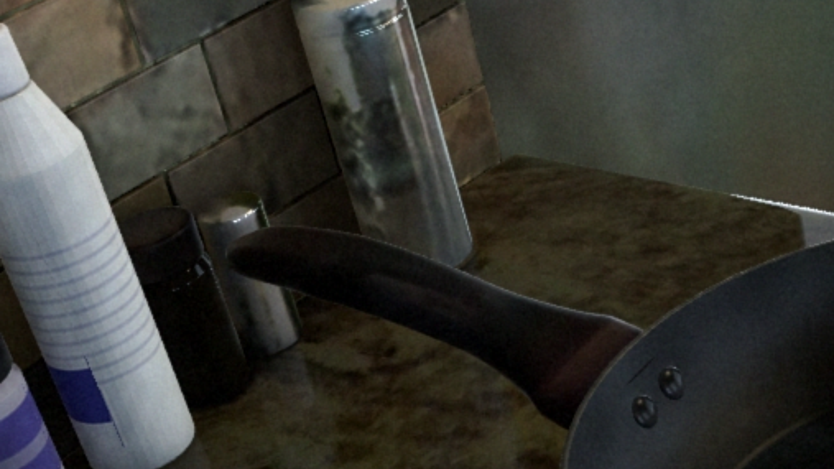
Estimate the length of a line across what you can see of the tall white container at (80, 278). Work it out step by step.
Physical span ≈ 4.9 cm
Endpoints: (19, 302), (130, 260)
Span in the image = √((130 - 19)² + (302 - 260)²) = 119 px
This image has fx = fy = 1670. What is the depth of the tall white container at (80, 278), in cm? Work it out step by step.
Depth = focal length · physical span / span in the image = 1670 · 4.9 / 119 = 68.8 cm
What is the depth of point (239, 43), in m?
0.795
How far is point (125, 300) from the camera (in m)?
0.707
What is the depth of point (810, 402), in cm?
48.9
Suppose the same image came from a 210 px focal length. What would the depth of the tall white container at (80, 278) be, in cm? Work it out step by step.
Depth = focal length · physical span / span in the image = 210 · 4.9 / 119 = 8.6 cm
